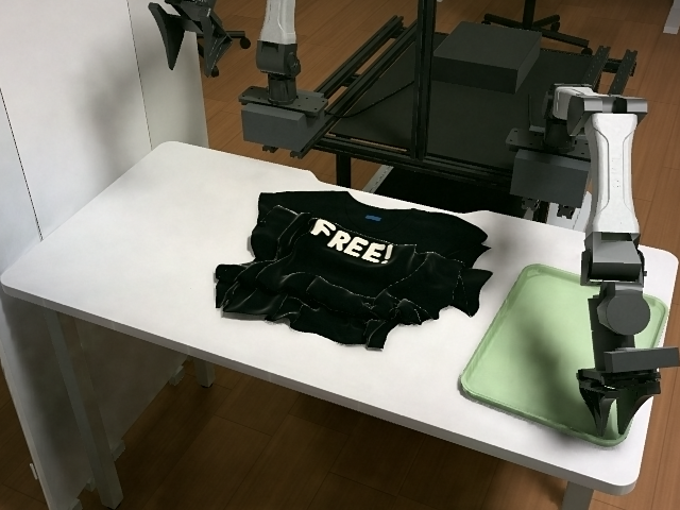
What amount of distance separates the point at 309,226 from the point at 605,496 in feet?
3.479

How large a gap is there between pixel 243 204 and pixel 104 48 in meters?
0.438

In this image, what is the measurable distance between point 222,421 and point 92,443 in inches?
18.05

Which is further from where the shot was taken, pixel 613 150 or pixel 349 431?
pixel 349 431

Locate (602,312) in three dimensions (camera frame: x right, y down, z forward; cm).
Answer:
(35.3, 7.8, 110.0)

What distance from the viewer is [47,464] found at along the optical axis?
72.27 inches

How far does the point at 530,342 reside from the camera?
1.384 m

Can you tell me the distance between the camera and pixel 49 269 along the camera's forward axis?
1560 millimetres

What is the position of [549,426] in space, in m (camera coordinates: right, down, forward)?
(0.317, 0.260, 1.237)

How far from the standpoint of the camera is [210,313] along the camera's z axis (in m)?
1.452

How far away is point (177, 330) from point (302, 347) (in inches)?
8.86

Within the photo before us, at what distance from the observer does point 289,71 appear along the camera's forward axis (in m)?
1.737

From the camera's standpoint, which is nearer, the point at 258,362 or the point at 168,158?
the point at 258,362

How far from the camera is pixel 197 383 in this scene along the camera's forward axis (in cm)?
234.3

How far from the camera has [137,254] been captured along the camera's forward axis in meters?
1.595

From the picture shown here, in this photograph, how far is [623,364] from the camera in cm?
106.9

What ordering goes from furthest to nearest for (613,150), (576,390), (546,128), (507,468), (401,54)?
1. (401,54)
2. (507,468)
3. (546,128)
4. (576,390)
5. (613,150)
